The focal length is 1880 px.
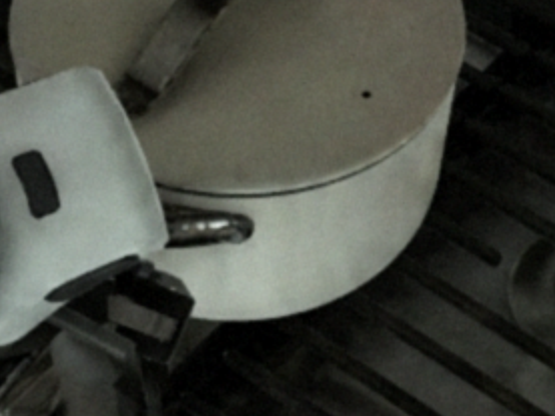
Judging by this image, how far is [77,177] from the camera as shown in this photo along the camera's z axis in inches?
23.22

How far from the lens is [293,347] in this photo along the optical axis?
964 millimetres

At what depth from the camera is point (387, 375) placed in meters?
1.005

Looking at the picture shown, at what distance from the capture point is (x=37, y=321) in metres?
0.610

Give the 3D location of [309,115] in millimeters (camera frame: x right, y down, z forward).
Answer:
(13, -39, 799)

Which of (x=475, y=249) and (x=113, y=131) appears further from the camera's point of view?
(x=475, y=249)

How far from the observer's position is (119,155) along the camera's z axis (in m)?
0.592

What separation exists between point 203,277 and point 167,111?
76 millimetres

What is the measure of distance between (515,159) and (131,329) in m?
0.390

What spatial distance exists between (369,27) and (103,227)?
0.277 m

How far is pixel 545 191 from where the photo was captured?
1099 millimetres

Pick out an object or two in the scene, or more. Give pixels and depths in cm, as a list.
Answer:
- white pot lid [277,71]: 81.5 cm

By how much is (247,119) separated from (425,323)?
0.271 m

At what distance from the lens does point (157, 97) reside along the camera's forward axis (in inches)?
31.35

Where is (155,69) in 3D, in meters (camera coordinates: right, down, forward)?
(-0.052, -0.059, 0.801)

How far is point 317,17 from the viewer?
836mm
